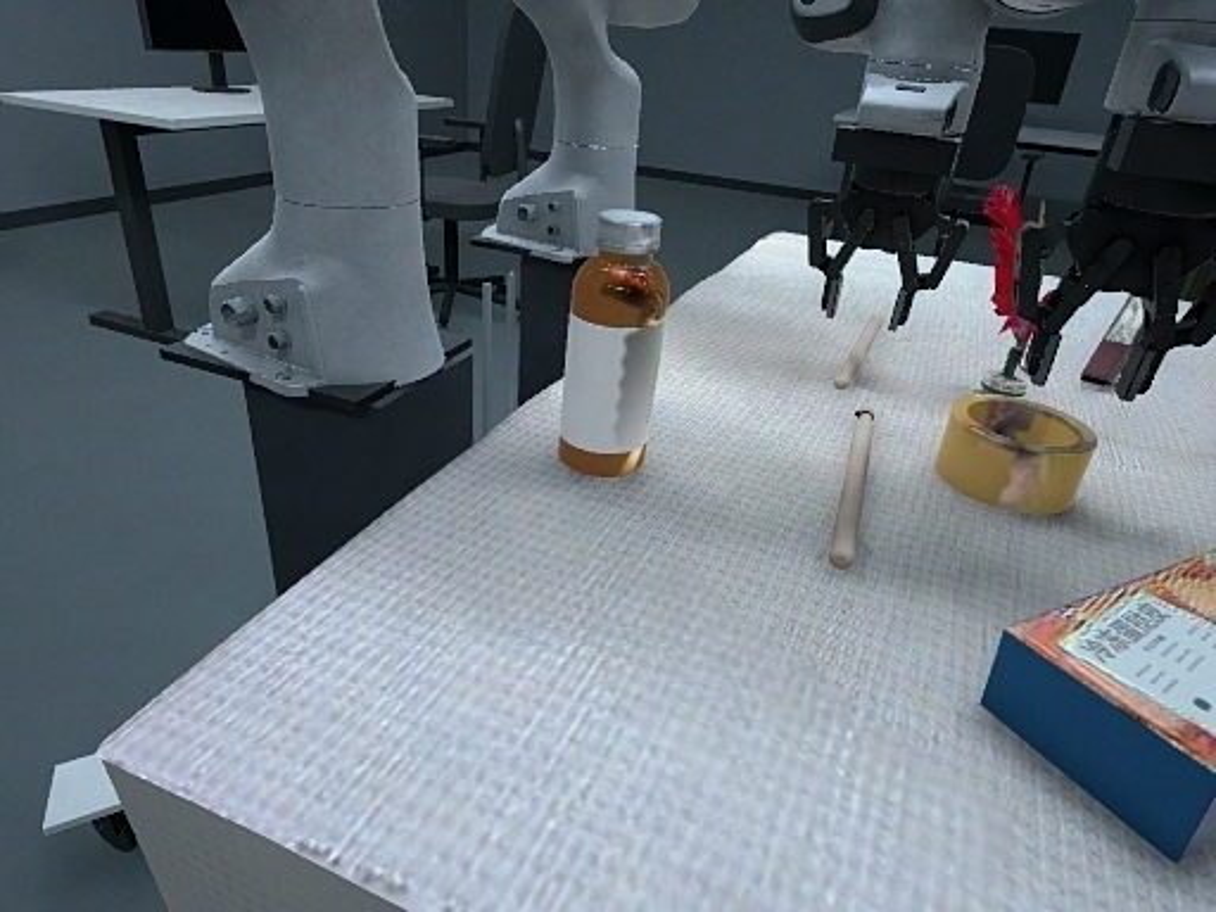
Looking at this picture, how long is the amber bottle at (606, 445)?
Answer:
around 5.9 in
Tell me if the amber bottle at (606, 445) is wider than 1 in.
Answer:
yes
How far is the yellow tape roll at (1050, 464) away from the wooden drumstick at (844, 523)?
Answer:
around 6.2 in
